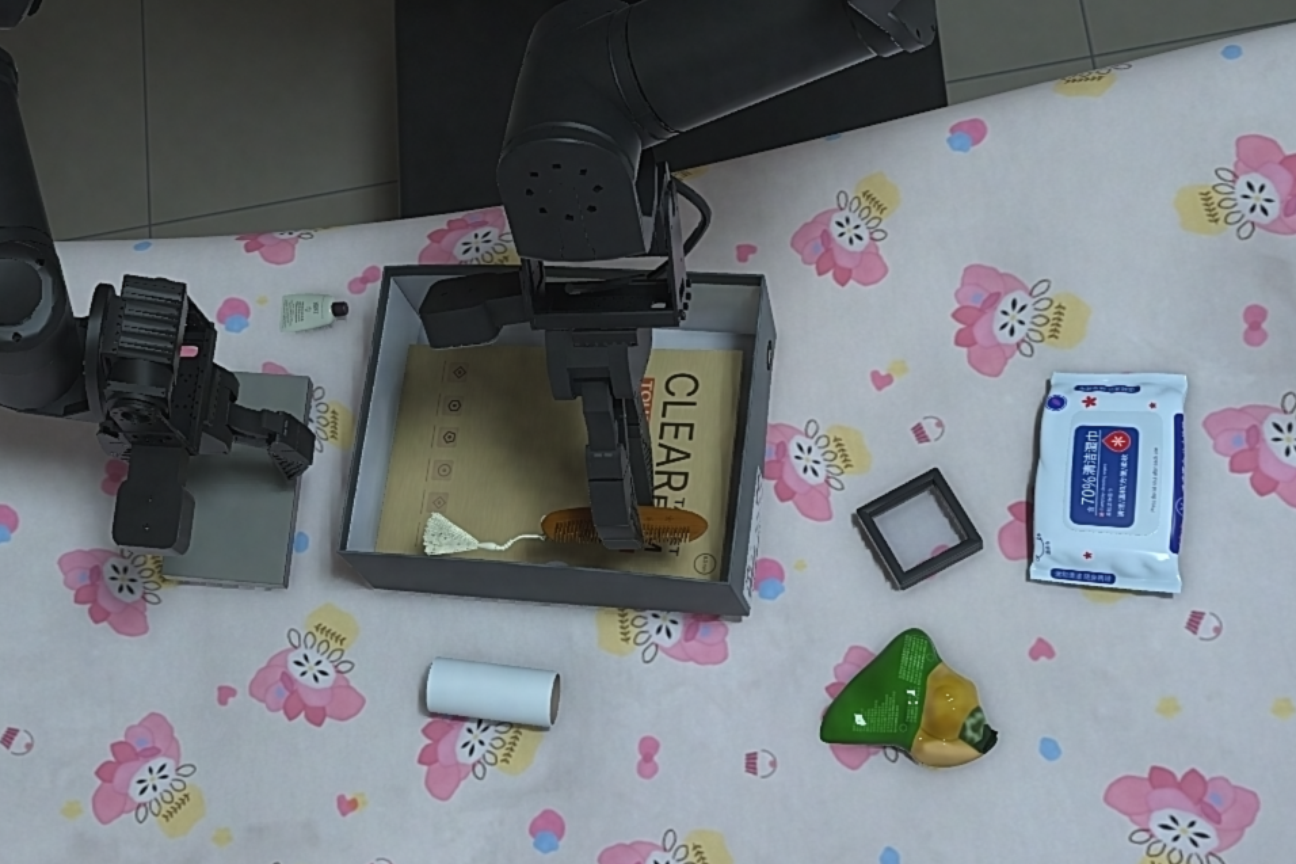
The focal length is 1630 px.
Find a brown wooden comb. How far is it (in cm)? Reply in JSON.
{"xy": [439, 533], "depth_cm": 121.8}
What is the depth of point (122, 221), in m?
2.188
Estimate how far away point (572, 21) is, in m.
0.922
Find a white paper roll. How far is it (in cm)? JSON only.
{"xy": [448, 676], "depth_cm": 127.0}
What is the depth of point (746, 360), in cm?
131.0
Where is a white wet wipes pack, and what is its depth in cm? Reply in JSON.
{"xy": [1115, 427], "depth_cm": 120.5}
